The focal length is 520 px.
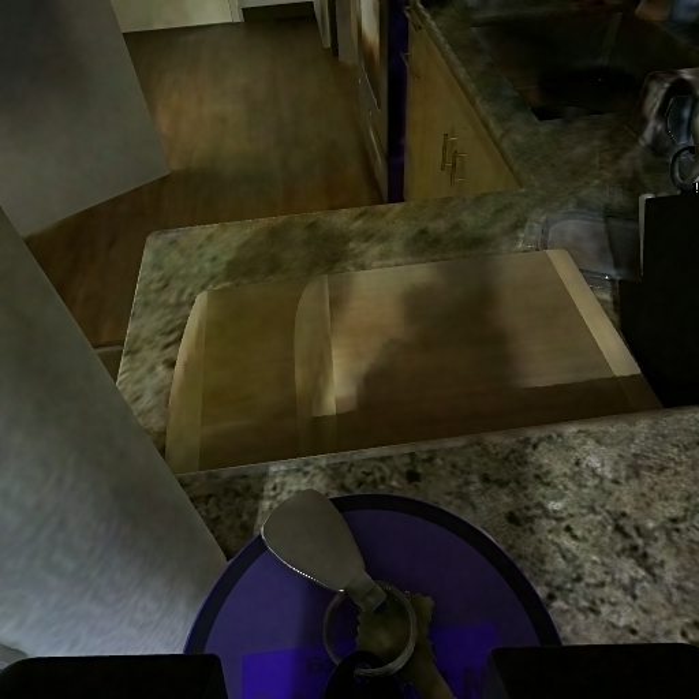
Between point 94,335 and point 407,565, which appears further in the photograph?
point 94,335

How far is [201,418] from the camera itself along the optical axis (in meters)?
0.527

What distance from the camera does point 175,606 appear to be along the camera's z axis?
243 mm

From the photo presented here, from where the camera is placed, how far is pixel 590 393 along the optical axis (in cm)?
52.3

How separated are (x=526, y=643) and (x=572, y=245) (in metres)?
0.635

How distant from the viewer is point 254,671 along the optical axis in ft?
0.491

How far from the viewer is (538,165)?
822 mm

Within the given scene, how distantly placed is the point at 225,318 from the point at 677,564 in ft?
1.599

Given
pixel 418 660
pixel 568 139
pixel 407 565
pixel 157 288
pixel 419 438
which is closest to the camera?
pixel 418 660

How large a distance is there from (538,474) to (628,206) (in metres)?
0.544

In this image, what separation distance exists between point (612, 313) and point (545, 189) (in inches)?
10.24

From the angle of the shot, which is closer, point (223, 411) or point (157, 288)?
point (223, 411)

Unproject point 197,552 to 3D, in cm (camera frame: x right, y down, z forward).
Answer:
(-7.7, 10.3, 26.3)

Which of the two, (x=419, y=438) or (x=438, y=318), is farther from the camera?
(x=438, y=318)

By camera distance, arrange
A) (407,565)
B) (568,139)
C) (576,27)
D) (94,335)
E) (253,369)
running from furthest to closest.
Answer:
(94,335) > (576,27) > (568,139) > (253,369) > (407,565)

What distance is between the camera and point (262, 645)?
0.154 metres

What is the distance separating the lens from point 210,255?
72.0 cm

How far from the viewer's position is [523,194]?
2.543 ft

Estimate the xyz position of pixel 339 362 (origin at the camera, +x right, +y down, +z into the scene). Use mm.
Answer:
(-11, 14, 565)

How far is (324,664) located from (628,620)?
0.243 meters

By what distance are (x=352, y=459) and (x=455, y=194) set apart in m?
1.104

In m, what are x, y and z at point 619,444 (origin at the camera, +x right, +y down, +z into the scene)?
(0.197, 0.069, 0.381)

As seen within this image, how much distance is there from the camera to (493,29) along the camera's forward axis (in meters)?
1.271
